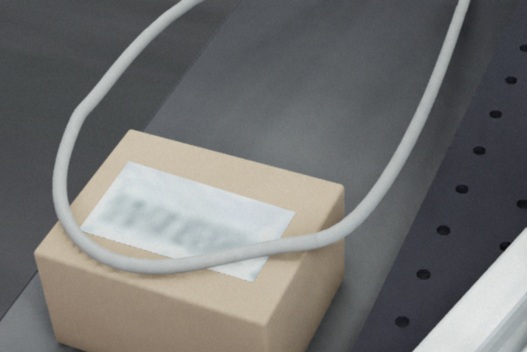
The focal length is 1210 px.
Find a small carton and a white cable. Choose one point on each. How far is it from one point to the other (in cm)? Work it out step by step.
Small carton: pixel (296, 289), depth: about 42.2 cm
White cable: pixel (312, 241), depth: about 41.7 cm
Difference across the image: about 1.8 cm
Depth difference = 42.2 - 41.7 = 0.5 cm
Straight-line distance = sqrt(difference across the image^2 + depth difference^2) = sqrt(1.8^2 + 0.5^2) = 1.9 cm
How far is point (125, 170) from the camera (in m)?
0.459
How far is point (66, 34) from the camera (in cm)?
183.4
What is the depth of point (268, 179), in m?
0.451
